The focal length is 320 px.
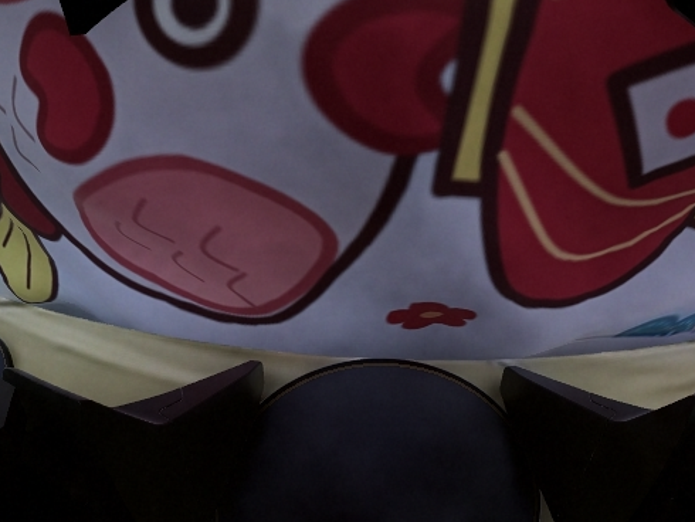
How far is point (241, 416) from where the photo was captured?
0.274ft

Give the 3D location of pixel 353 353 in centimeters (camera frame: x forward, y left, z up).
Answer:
(12.5, -0.2, -3.7)

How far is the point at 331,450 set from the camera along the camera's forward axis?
3.65 inches

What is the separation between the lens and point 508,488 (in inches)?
3.15

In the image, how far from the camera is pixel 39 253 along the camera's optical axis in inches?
4.43

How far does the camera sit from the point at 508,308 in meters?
0.09

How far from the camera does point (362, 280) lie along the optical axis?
0.310ft

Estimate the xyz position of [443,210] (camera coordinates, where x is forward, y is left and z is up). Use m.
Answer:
(0.066, -0.020, 0.011)

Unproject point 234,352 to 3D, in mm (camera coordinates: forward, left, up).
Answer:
(120, 45, -36)

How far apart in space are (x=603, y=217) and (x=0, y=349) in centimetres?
27.6

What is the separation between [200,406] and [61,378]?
0.380 feet

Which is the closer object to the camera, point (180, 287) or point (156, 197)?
point (156, 197)

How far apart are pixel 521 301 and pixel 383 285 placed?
0.143 ft

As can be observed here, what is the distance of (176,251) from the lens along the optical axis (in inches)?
3.61

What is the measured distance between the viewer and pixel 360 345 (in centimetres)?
12.1

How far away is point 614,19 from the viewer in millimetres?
28

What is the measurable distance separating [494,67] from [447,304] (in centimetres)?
7.2

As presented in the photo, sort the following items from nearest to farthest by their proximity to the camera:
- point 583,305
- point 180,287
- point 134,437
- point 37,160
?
point 134,437 → point 37,160 → point 583,305 → point 180,287

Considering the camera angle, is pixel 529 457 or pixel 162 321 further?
pixel 162 321

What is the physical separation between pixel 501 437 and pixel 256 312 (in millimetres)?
97

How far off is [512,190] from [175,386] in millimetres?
132

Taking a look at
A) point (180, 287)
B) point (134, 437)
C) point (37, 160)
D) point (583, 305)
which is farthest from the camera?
point (180, 287)

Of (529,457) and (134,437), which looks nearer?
(134,437)
